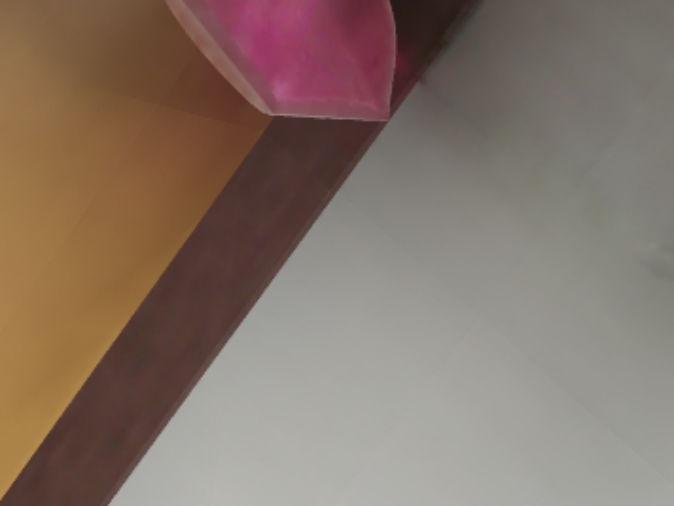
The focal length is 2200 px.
Need depth of the point at (383, 160) from the camera. I need it in centimetres. A rough figure will do. Don't use digits. -> One hundred fifty-six centimetres
Say how far the point at (301, 144) is from the point at (455, 381). I need it in centimetres. A rough figure will do. Don't use digits. -> Twenty centimetres
Checking: how far is the point at (455, 289) from my camera right now, in centimetres? A rough figure will do. Don't use digits. -> One hundred fifty-three centimetres
What's the length of the vector from the point at (247, 199) to the point at (459, 307), in centimetres? A rough figure will do. Don't use digits. -> Eighteen centimetres
Compute the depth of the point at (459, 307) in camera coordinates. I need it in centimetres. A rough figure will do. Don't use digits. -> One hundred fifty-three centimetres
Find the depth of the point at (247, 199). I need it in centimetres. A rough figure will do. Don't use digits. -> One hundred sixty centimetres
How far away from the viewer does the point at (455, 381) sit, in centimetres? A rough figure will do. Don't use digits. -> One hundred fifty-three centimetres
